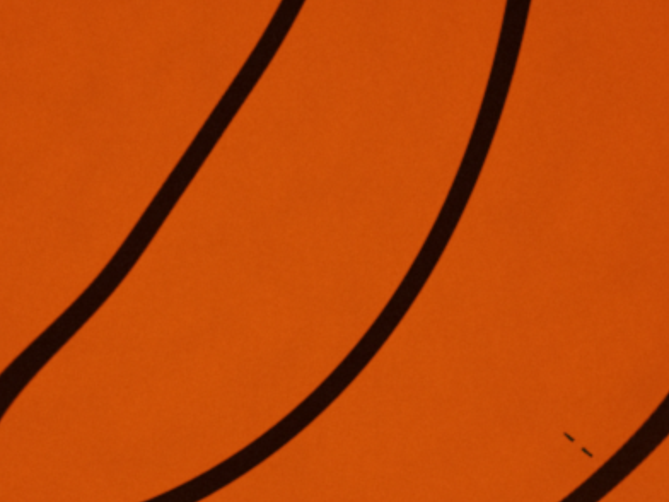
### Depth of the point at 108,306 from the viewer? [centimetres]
10

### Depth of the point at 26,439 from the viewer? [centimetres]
7

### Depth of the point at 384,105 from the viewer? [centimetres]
12

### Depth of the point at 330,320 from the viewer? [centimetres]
10

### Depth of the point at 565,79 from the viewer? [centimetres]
10

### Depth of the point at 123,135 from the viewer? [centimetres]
11

